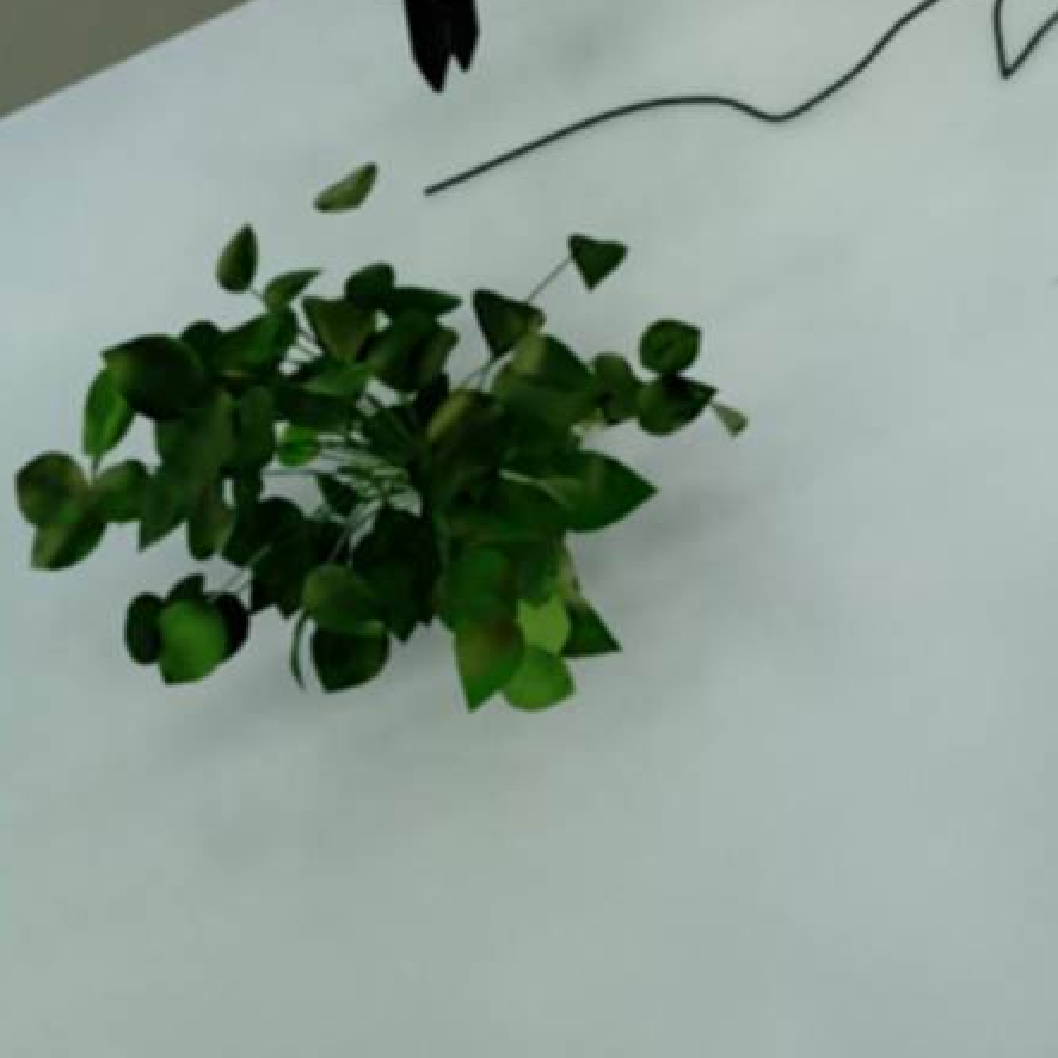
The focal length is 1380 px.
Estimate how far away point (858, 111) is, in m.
1.081
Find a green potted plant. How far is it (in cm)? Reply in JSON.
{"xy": [459, 459], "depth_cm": 71.1}
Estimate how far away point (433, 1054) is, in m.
0.862
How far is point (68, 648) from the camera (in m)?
1.007
